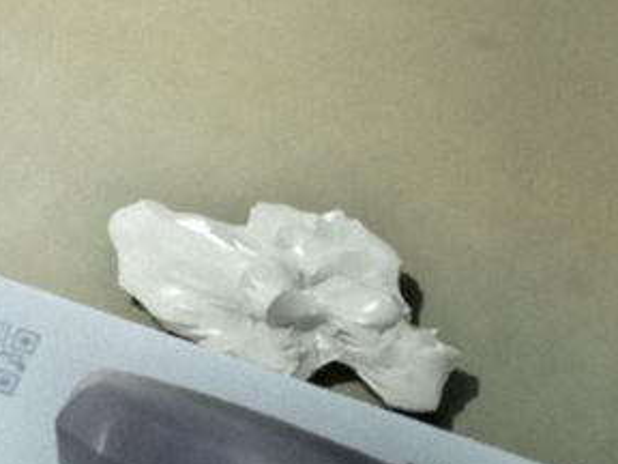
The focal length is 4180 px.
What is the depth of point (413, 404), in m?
0.621
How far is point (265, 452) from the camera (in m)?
0.569
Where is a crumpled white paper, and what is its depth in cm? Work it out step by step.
Pixel: (331, 273)
Edges: (107, 223), (435, 332)
Apparent size = √((435 - 107)² + (332 - 223)²) = 346 px
Actual size ≈ 5.3 cm
Depth = focal length × actual size / apparent size = 4180 × 5.3 / 346 = 64.0 cm
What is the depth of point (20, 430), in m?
0.595
